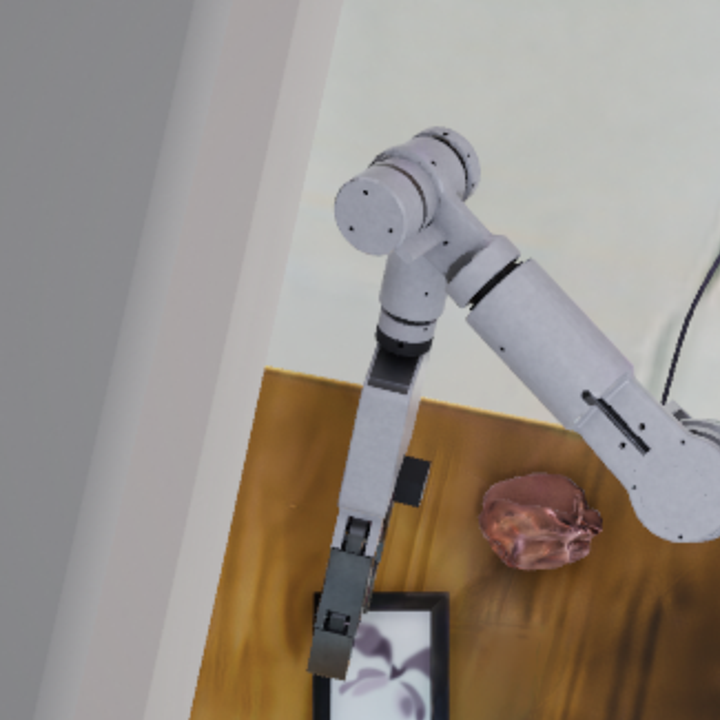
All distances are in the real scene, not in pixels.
Length of the straight line joining pixel (402,479) and pixel (322,681)? Reply in plain English.

Pixel (402,479) and pixel (322,681) are 23 centimetres apart.

What's the distance to pixel (258,568) from the camera position? Reply in plain English.

The depth of pixel (258,568) is 433 centimetres.

camera to pixel (344,552) distance pls
Reply in plain English.

The scene depth at pixel (344,552) is 414 centimetres.

